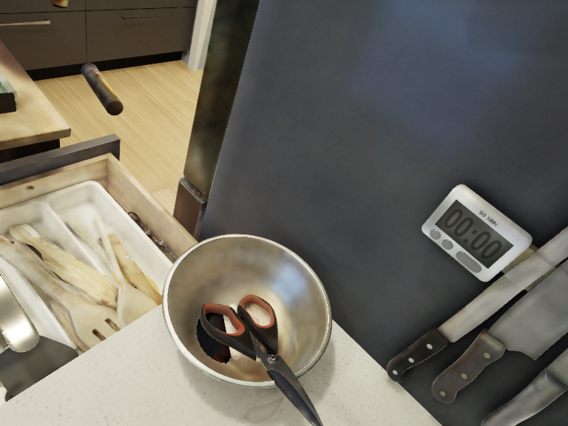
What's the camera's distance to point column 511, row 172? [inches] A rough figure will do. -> Around 13 inches.
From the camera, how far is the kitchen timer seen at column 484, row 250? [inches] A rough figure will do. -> It's 14 inches away.
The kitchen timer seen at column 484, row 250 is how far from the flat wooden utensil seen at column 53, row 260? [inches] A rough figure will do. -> About 24 inches.
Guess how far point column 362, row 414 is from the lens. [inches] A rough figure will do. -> Its depth is about 19 inches.
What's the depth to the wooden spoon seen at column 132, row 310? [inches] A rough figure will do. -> Approximately 22 inches.
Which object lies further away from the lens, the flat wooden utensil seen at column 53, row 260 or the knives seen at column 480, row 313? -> The flat wooden utensil lies farther out.
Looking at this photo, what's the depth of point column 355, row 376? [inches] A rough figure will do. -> The depth is 20 inches.
